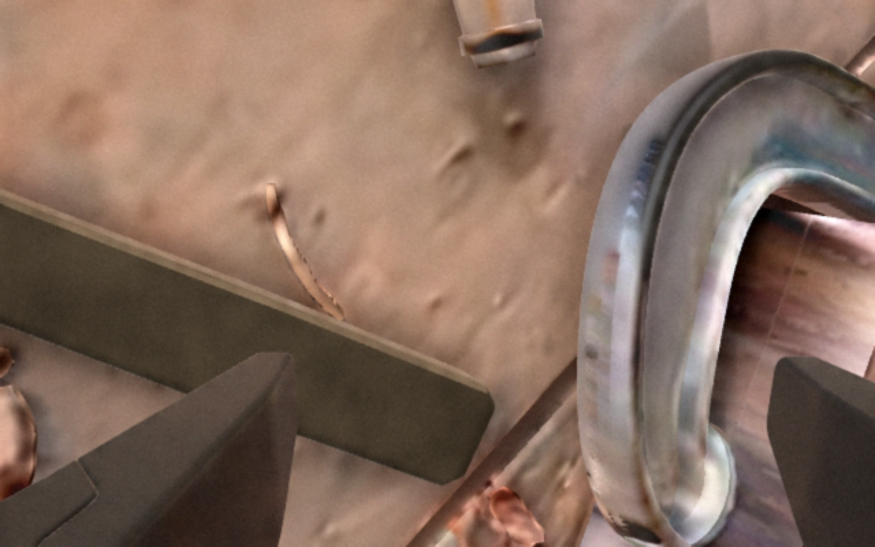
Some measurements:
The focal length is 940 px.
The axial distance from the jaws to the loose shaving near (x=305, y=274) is 124 mm.
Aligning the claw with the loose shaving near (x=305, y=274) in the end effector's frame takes 46 mm left and 35 mm down.
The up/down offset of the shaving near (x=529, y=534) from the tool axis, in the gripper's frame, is 125 mm down.
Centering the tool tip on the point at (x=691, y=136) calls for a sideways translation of 59 mm right.
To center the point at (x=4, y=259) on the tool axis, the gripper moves 100 mm left and 13 mm down.
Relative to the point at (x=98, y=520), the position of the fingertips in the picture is higher.
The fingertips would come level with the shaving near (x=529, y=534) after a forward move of 136 mm.
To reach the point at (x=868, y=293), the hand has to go right.
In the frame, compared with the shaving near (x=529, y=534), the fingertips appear higher.
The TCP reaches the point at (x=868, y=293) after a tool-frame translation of 98 mm right, 39 mm down and 121 mm forward.
